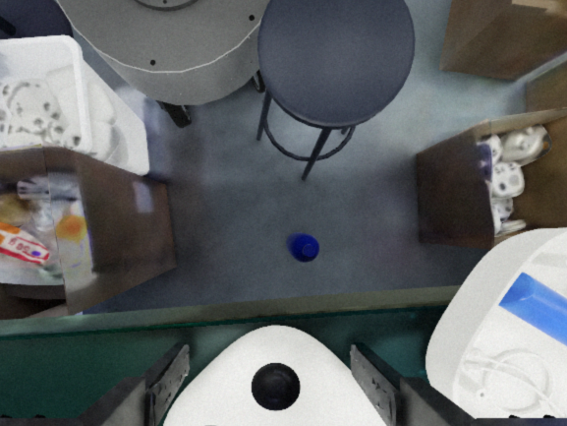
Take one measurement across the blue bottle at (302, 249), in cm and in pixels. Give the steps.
True span ≈ 9.0 cm
Opposite edges: (302, 233), (302, 262)
Apparent span = 262 − 233 = 29 px
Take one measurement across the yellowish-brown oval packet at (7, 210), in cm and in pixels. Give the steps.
True span ≈ 6.5 cm
Opposite edges: (7, 194), (7, 223)
Apparent span = 223 − 194 = 29 px
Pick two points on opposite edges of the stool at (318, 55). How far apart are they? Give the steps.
True span ≈ 28.9 cm
Opposite edges: (267, 4), (377, 114)
Apparent span = √((377 − 267)² + (114 − 4)²) = 156 px
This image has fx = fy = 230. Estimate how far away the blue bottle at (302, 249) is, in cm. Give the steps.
Depth = focal length × true span ÷ apparent span = 230 × 9.0 ÷ 29 = 71.4 cm
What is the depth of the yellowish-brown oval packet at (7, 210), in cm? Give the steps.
Depth = focal length × true span ÷ apparent span = 230 × 6.5 ÷ 29 = 51.6 cm
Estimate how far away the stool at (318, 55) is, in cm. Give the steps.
Depth = focal length × true span ÷ apparent span = 230 × 28.9 ÷ 156 = 42.6 cm
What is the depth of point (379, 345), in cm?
12.3
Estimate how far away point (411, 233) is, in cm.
87.7
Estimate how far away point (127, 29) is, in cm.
51.7
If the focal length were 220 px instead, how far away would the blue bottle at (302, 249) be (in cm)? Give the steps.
Depth = focal length × true span ÷ apparent span = 220 × 9.0 ÷ 29 = 68.3 cm
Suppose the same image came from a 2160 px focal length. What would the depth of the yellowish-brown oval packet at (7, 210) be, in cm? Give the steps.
Depth = focal length × true span ÷ apparent span = 2160 × 6.5 ÷ 29 = 484.1 cm
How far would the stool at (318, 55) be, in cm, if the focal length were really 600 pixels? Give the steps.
Depth = focal length × true span ÷ apparent span = 600 × 28.9 ÷ 156 = 111.2 cm
